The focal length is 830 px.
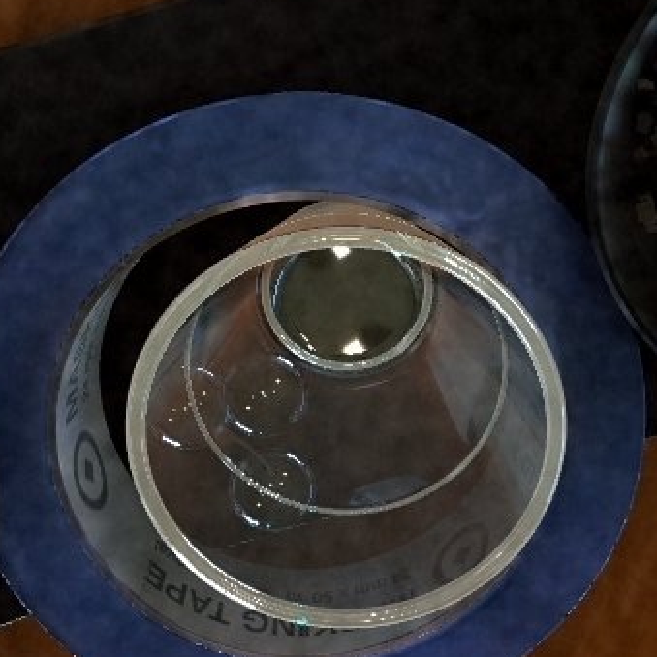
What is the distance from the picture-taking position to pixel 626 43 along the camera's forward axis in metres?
0.10

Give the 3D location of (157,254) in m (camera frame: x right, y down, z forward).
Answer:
(-0.031, -0.014, 0.153)

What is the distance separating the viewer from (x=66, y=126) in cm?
13.9

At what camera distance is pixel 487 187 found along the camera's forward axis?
11.9 cm

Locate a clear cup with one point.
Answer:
(388, 411)

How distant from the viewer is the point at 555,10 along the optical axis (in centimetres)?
13.4

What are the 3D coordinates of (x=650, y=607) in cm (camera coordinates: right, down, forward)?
(7.6, 6.5, 19.7)

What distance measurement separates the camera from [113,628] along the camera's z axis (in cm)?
13.9

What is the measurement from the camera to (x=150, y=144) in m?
0.12

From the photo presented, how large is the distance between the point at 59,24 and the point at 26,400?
0.224 ft

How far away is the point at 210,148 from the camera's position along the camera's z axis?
117 mm

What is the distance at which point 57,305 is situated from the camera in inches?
4.86

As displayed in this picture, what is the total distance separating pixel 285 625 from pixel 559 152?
0.10 meters
